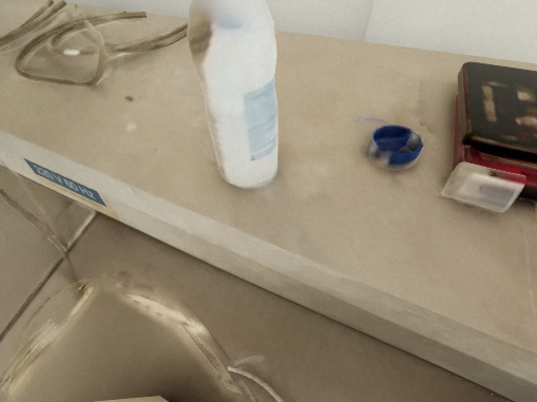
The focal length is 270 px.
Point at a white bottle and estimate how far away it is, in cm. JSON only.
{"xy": [238, 121], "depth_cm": 17.0}
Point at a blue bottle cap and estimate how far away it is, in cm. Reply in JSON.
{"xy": [402, 147], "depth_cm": 22.7}
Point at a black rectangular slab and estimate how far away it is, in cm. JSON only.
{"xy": [492, 110], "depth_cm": 20.5}
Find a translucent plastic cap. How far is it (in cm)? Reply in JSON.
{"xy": [486, 190], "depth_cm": 17.2}
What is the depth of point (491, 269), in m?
0.165
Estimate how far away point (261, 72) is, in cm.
15.1
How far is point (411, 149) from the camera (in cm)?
22.2
